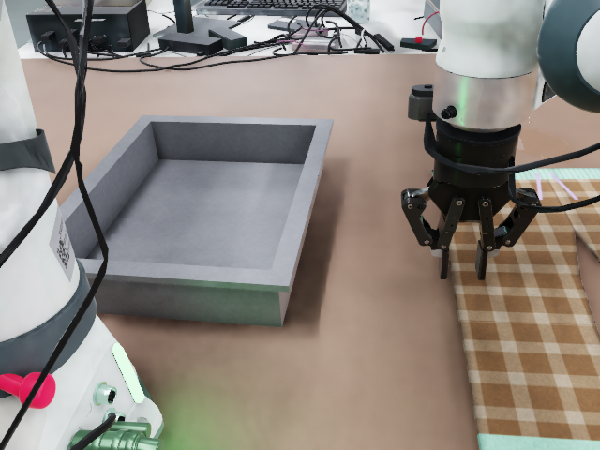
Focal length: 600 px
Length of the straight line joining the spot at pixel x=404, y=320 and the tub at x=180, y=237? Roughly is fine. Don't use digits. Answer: Thirty-one centimetres.
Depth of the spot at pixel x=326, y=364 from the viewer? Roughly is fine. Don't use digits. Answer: Fifty-eight centimetres.
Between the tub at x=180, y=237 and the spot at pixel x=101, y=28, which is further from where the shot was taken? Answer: The spot at pixel x=101, y=28.
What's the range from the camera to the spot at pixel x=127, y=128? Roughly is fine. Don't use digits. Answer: One hundred five centimetres.
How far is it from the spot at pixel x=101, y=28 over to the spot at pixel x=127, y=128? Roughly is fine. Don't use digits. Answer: Fifty centimetres.
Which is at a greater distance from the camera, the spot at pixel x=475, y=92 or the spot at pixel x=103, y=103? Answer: The spot at pixel x=103, y=103.
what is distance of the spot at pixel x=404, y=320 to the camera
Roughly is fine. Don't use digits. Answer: Sixty-two centimetres.
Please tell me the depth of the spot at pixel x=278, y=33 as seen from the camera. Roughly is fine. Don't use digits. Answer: One hundred fifty-one centimetres.
